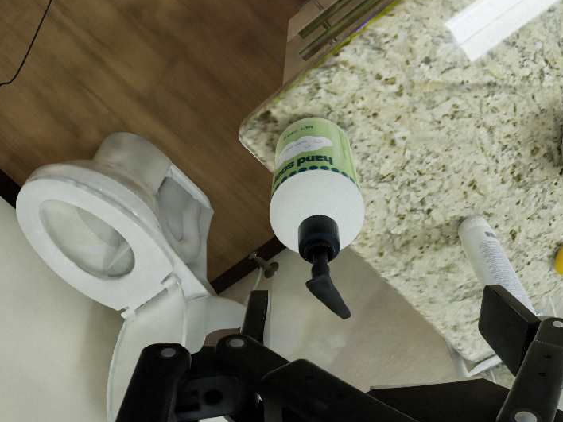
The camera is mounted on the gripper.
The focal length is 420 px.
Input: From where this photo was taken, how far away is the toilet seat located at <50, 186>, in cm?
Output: 89.5
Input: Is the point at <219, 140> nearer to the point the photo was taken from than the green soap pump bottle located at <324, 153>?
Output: nope
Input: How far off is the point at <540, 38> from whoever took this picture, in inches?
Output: 12.2
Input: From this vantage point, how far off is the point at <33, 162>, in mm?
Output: 1342
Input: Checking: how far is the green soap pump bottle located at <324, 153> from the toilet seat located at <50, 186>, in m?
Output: 0.834
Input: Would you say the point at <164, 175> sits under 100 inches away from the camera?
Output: yep
